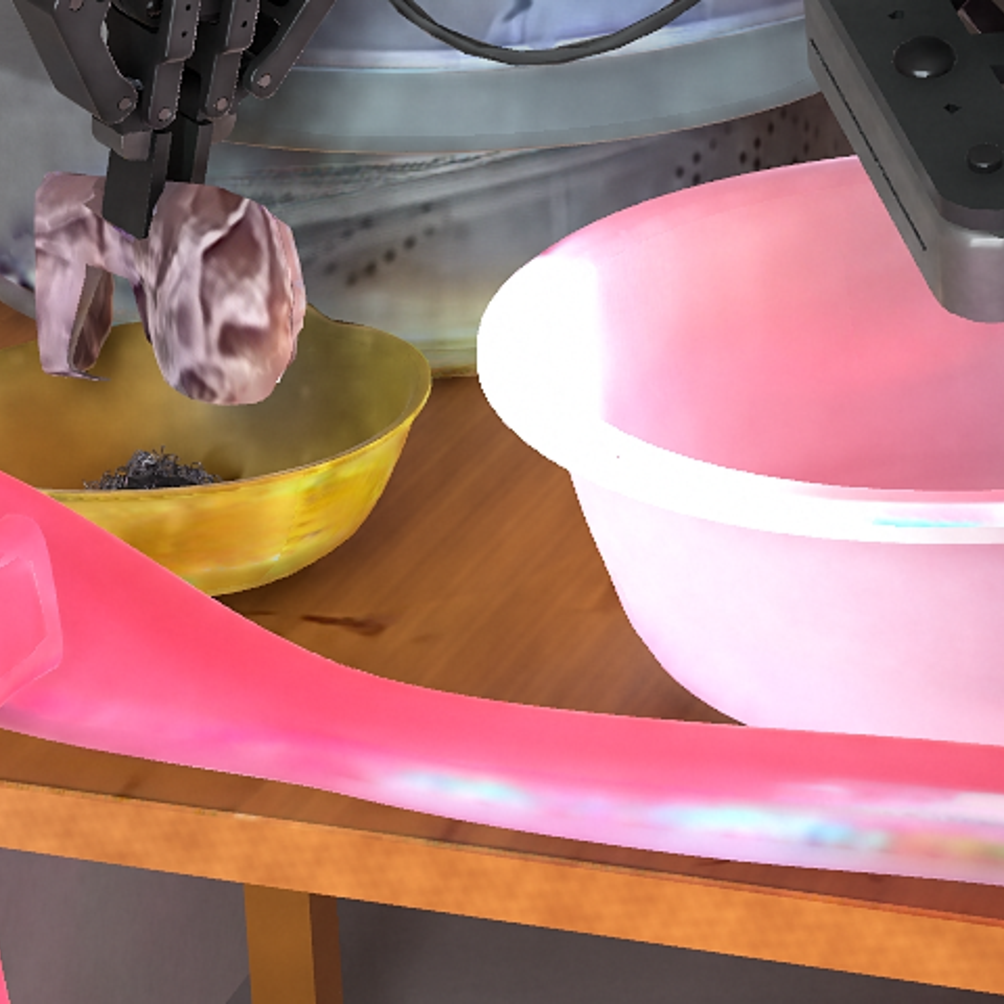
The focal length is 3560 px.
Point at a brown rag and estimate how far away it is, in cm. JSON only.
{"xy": [233, 298], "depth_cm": 111.9}
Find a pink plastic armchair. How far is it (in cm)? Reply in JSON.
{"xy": [57, 639], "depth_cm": 85.5}
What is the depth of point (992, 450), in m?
1.238
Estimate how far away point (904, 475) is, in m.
1.231
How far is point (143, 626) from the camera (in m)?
0.893
